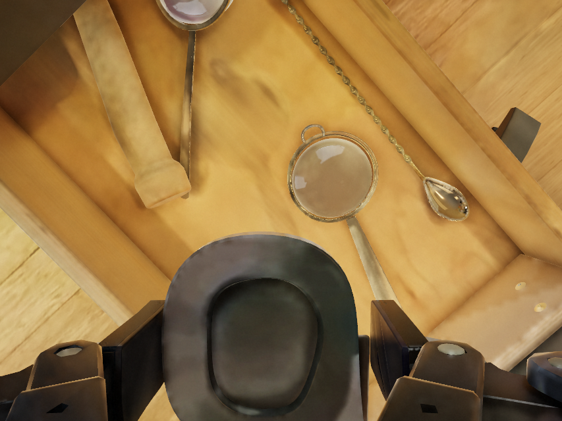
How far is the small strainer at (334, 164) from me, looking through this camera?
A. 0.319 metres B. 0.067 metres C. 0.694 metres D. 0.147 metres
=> A.
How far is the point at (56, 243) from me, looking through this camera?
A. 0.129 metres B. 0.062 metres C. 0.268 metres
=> C.
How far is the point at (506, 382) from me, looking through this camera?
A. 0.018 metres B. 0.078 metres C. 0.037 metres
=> B.
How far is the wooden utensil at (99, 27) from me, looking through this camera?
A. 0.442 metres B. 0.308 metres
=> B.
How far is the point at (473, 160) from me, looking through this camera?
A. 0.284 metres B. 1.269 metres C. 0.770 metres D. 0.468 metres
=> A.
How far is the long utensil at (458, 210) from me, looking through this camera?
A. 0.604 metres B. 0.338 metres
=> B.
